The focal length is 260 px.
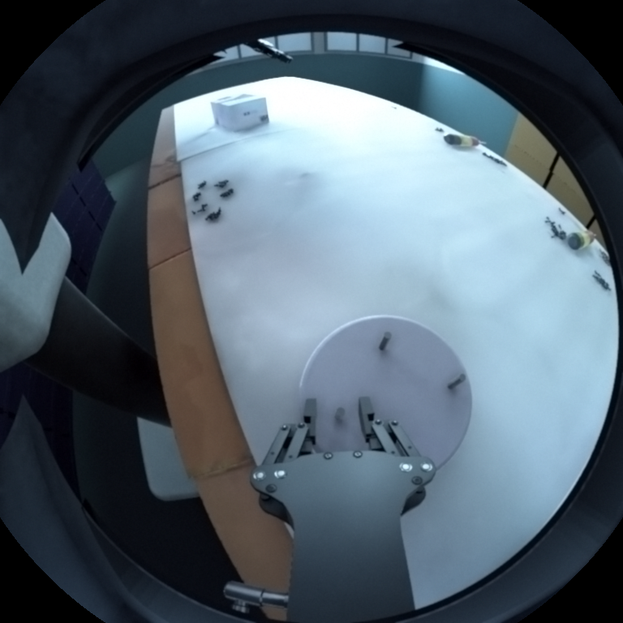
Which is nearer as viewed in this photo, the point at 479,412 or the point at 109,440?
the point at 479,412

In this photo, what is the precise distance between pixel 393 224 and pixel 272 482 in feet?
1.257

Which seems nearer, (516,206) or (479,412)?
(479,412)

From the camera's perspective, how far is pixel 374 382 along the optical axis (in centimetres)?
19.7

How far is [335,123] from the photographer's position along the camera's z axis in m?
0.670

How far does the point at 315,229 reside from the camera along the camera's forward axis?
37.5 cm

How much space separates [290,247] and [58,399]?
5.115 feet

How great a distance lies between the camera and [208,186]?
47.6 cm

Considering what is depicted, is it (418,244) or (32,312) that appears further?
(418,244)

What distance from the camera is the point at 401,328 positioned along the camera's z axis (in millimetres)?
222

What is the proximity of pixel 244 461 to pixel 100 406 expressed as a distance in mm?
1327

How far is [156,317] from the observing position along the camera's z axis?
30.6 centimetres

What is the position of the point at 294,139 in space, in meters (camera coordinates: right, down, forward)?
(-0.047, -0.466, 0.592)

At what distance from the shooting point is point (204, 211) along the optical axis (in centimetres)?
42.3

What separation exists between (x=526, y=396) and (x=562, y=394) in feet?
0.249

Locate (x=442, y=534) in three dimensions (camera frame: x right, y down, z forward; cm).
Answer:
(12.6, 21.5, 15.8)

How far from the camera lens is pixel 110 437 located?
2.899 ft
